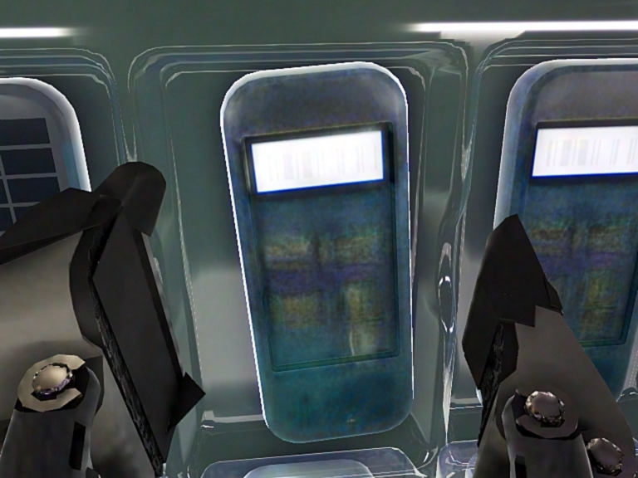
<question>Guess how far the spot at pixel (74,416) is from the lens. Answer in a sentence.</question>
<answer>The depth is 2.9 in.</answer>
<question>Could you estimate how far the spot at pixel (399,158) is from the camera? Tell me briefly.</question>
<answer>Approximately 6.7 in.</answer>
<question>Tell me how far into the scene the spot at pixel (522,164) sits, measured from the camera. Tell me briefly.</question>
<answer>Roughly 6.9 in from the viewpoint.</answer>
<question>Next: depth of the spot at pixel (626,123) minus depth of the spot at pixel (147,358). Tell me briefly.</question>
<answer>2.6 in, approximately.</answer>
<question>What depth does the camera see the spot at pixel (250,216) at? Answer in a sentence.</question>
<answer>That's 6.8 in.</answer>
<question>What's the camera depth reading for the spot at pixel (395,185)? Tell me briefly.</question>
<answer>Maybe 6.8 in.</answer>
